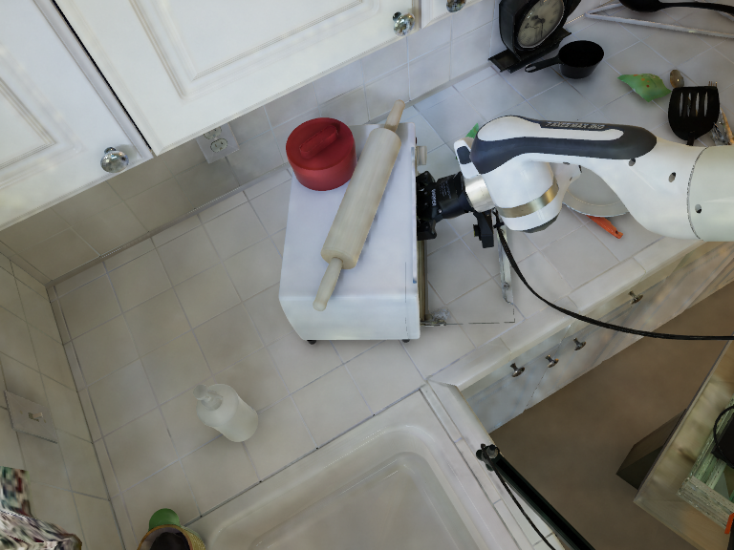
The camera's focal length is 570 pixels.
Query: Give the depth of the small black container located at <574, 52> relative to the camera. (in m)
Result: around 1.35 m
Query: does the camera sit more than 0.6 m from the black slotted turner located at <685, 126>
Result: yes
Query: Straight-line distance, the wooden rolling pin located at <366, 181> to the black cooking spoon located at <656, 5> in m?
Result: around 0.99 m
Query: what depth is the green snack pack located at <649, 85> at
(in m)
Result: around 1.27 m
